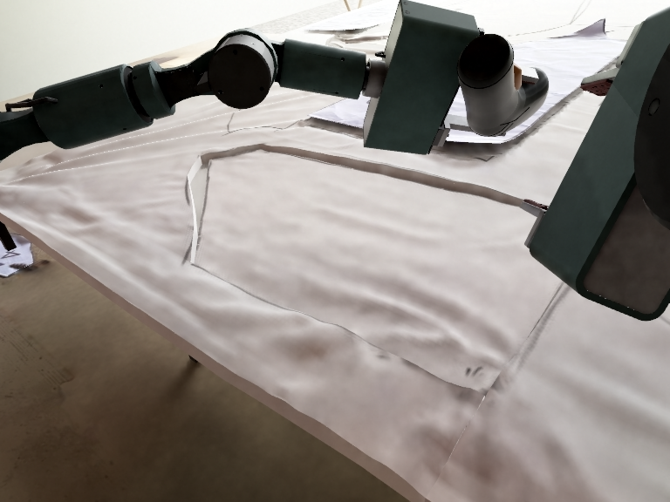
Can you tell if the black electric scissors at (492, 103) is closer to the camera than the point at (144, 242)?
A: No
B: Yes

B: Yes

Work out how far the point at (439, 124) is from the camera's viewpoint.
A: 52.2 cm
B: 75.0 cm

A: 52.2 cm

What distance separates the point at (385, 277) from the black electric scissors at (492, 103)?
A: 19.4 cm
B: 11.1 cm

A: 19.4 cm

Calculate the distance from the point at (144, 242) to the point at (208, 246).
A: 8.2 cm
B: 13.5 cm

A: 8.2 cm

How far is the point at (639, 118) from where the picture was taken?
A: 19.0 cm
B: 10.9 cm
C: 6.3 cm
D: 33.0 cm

B: 10.9 cm

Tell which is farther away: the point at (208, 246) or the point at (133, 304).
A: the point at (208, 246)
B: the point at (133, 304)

A: the point at (208, 246)

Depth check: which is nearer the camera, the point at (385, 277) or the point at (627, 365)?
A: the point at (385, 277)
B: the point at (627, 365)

B: the point at (627, 365)

